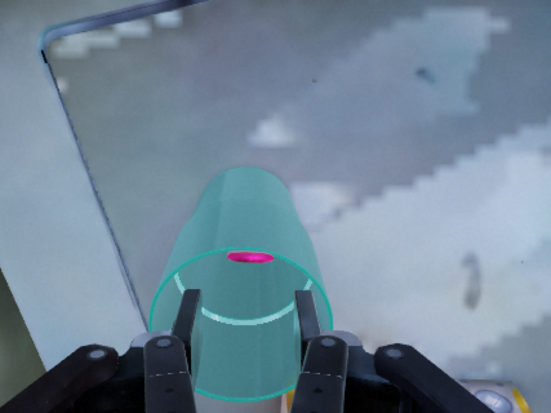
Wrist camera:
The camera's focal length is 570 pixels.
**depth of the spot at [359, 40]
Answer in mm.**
351

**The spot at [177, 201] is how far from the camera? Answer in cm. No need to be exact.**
39

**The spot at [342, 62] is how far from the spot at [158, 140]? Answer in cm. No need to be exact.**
13

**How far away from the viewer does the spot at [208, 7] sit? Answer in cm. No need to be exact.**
34

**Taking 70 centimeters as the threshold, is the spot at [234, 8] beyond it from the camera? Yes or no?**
No

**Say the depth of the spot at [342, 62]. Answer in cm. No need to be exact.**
36

